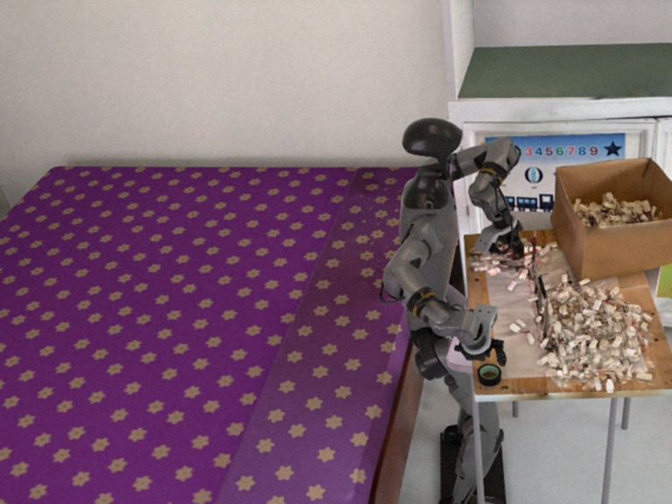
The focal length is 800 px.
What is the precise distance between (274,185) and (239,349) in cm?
96.6

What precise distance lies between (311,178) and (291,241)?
0.433 meters

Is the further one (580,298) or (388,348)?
(388,348)

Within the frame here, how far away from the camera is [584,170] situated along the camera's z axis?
2.132 meters

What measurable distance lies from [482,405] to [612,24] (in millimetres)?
1472

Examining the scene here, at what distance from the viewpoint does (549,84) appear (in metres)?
2.647

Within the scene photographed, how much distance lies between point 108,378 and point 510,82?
1635 millimetres

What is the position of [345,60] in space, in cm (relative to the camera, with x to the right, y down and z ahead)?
(3.7, -76.4, 318.7)

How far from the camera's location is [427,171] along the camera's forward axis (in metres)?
1.934

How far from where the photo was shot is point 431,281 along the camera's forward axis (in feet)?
6.568

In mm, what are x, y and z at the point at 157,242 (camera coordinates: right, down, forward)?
(-688, -35, 3067)

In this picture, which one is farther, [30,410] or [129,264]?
[129,264]

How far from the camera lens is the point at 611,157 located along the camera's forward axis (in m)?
2.610

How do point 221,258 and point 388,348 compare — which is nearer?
point 388,348

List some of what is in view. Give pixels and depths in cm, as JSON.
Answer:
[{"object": "black tape roll", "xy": [496, 381], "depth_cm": 176.2}]

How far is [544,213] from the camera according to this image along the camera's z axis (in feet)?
7.523

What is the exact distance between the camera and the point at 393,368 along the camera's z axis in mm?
2360

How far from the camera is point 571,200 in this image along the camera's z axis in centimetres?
218.5
